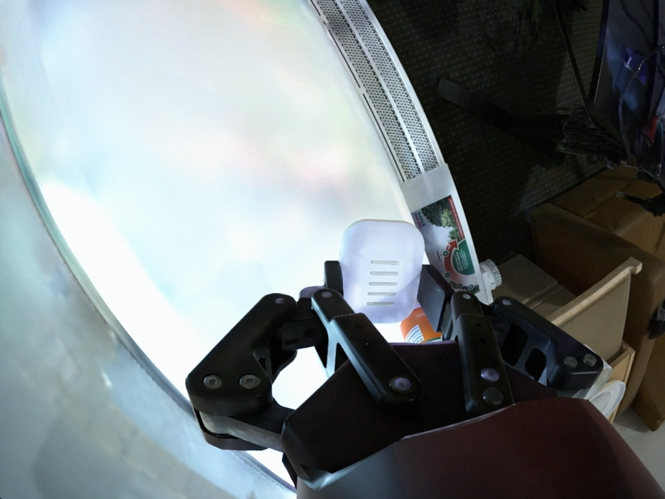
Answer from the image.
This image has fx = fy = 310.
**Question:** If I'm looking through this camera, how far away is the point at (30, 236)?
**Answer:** about 212 millimetres

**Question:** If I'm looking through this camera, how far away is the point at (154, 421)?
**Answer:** about 279 millimetres

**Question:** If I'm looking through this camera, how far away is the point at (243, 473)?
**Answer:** about 359 millimetres

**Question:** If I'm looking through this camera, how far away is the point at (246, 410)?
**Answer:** about 69 millimetres

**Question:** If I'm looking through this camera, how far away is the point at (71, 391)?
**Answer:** about 199 millimetres

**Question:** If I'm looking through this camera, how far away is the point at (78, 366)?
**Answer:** about 221 millimetres

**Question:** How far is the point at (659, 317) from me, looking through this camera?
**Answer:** about 459 millimetres

